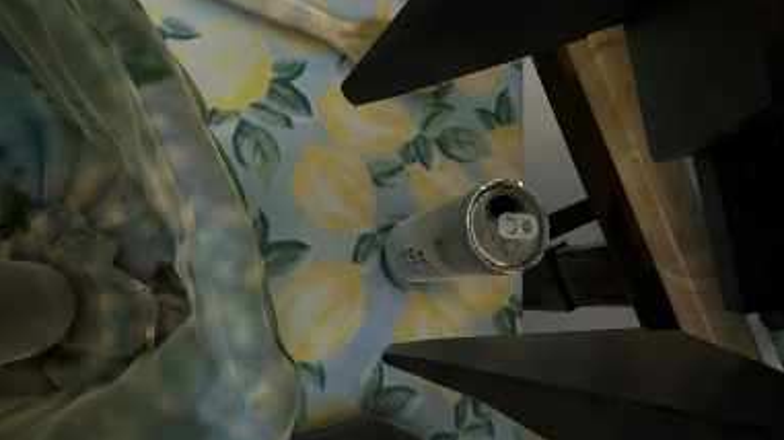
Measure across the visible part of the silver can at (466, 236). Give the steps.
True size ≈ 5.2 cm
Opposite edges: (462, 193), (471, 277)
Apparent size = sqrt((471 - 462)^2 + (277 - 193)^2) = 84 px
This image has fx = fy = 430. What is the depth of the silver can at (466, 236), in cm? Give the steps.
Depth = focal length * true size / apparent size = 430 * 5.2 / 84 = 26.6 cm
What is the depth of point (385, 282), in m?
0.380
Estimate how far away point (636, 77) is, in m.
0.115
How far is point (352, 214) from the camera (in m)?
0.378
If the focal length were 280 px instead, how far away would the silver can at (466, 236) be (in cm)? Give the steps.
Depth = focal length * true size / apparent size = 280 * 5.2 / 84 = 17.3 cm
